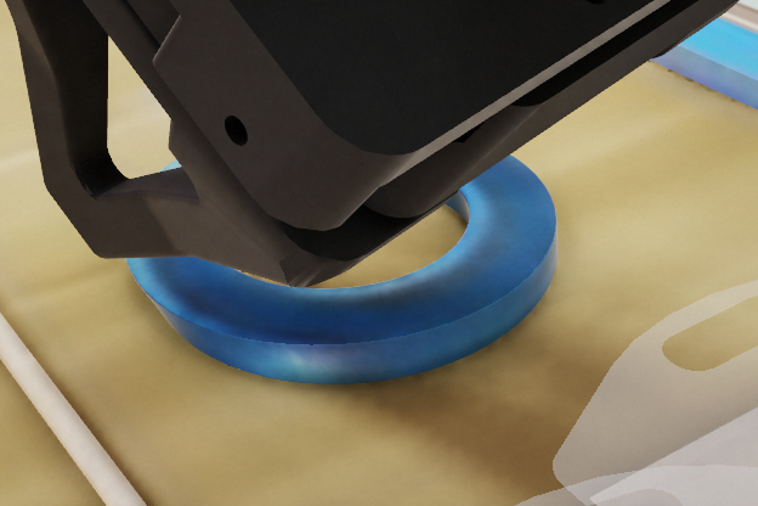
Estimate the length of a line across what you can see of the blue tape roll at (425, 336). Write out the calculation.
Real size ≈ 6.0 cm
Opposite edges: (184, 339), (557, 239)
Apparent size = √((557 - 184)² + (339 - 239)²) = 386 px
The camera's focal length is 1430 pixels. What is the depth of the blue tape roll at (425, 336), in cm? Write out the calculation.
Depth = focal length · real size / apparent size = 1430 · 6.0 / 386 = 22.2 cm
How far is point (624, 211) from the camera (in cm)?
24.4
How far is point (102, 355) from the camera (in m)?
0.219
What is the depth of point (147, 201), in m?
0.172
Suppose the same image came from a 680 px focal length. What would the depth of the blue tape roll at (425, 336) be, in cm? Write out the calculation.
Depth = focal length · real size / apparent size = 680 · 6.0 / 386 = 10.6 cm
